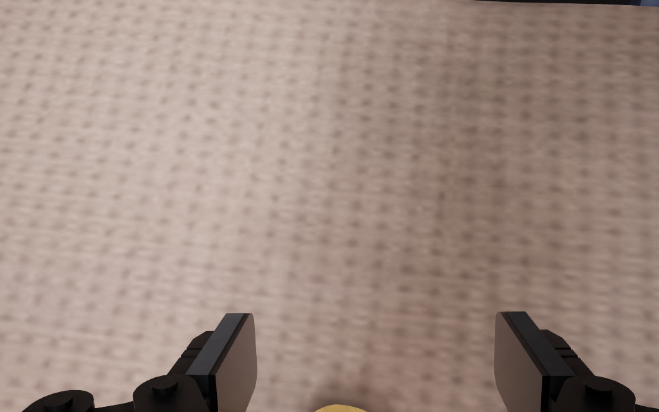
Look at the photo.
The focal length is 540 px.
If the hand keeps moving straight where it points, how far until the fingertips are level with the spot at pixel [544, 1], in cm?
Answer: 25.1
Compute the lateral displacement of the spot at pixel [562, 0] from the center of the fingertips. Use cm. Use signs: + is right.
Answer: +12.8
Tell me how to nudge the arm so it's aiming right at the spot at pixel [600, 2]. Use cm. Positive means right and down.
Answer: +15.2, -13.1
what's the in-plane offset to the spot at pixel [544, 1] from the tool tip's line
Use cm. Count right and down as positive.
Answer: +11.7, -13.2
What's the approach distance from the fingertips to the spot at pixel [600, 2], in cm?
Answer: 24.8
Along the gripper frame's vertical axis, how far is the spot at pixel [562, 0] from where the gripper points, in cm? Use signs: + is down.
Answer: -13.2
